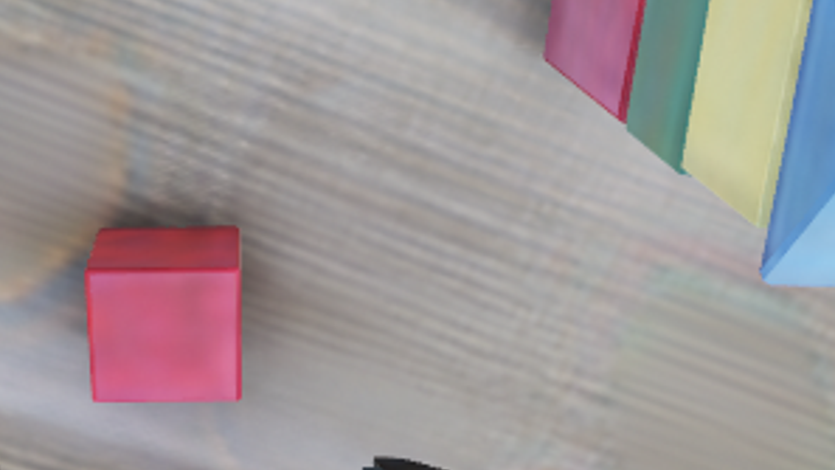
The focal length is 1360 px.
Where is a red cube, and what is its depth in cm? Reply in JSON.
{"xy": [184, 325], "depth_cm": 26.8}
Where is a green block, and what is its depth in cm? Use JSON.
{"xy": [670, 97], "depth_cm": 19.8}
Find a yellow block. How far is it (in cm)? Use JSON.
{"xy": [738, 37], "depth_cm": 17.2}
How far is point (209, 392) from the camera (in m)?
0.27
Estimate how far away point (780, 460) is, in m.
0.31
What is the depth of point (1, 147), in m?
0.28
